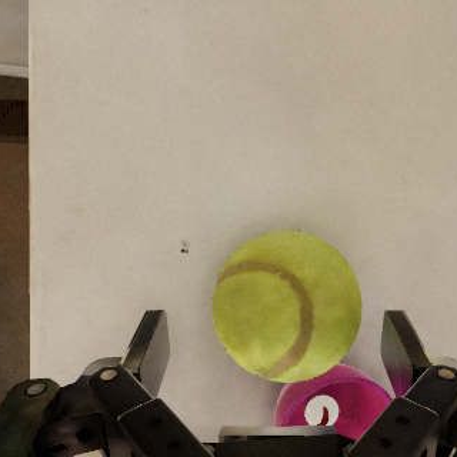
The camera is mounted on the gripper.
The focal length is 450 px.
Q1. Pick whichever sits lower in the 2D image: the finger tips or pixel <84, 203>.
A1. The finger tips.

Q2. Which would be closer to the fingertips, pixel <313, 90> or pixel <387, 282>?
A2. Pixel <387, 282>.

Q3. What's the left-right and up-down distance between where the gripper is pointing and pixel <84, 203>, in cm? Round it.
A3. 8 centimeters left, 4 centimeters up.

